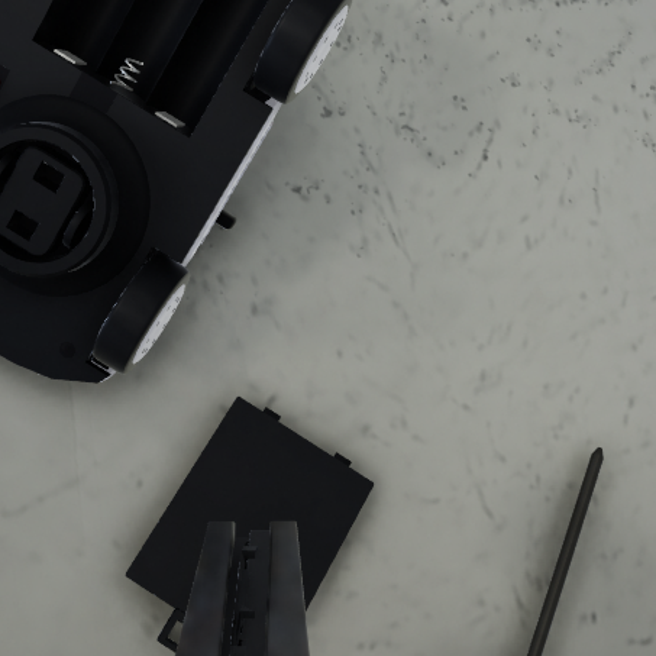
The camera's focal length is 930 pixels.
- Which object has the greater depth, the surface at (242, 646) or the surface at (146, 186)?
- It's the surface at (146, 186).
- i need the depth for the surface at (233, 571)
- 132mm, roughly.
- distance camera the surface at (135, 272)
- Around 226mm.
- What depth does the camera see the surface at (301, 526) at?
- That's 251mm.
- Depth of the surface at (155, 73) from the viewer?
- The depth is 226mm.
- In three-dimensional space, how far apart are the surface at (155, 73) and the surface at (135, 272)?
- roughly 50mm
